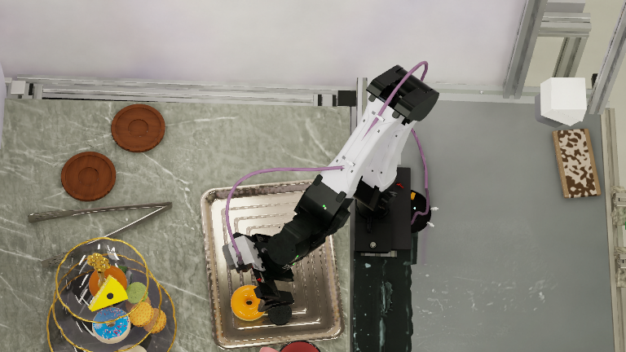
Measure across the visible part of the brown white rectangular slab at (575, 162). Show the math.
True span ≈ 7.6 cm
Opposite edges: (558, 166), (594, 159)
Apparent span = √((594 - 558)² + (166 - 159)²) = 37 px
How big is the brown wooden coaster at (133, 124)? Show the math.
True span ≈ 11.0 cm
Opposite edges: (110, 127), (165, 127)
Apparent span = 165 - 110 = 55 px
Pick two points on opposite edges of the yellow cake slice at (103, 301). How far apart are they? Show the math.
True span ≈ 6.5 cm
Opposite edges: (94, 311), (120, 284)
Apparent span = √((120 - 94)² + (311 - 284)²) = 37 px
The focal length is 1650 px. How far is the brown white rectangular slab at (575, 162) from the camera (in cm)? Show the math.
Depth = focal length · true span / apparent span = 1650 · 7.6 / 37 = 338.9 cm
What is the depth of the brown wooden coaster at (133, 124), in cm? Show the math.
Depth = focal length · true span / apparent span = 1650 · 11.0 / 55 = 330.0 cm
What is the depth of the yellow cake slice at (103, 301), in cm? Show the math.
Depth = focal length · true span / apparent span = 1650 · 6.5 / 37 = 289.9 cm
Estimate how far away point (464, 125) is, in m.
3.353
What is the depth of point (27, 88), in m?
3.385
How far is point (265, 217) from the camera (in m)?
3.239
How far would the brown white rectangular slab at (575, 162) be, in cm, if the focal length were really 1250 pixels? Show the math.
Depth = focal length · true span / apparent span = 1250 · 7.6 / 37 = 256.8 cm
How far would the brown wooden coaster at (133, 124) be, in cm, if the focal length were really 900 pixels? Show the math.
Depth = focal length · true span / apparent span = 900 · 11.0 / 55 = 180.0 cm
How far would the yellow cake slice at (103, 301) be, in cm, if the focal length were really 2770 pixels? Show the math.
Depth = focal length · true span / apparent span = 2770 · 6.5 / 37 = 486.6 cm
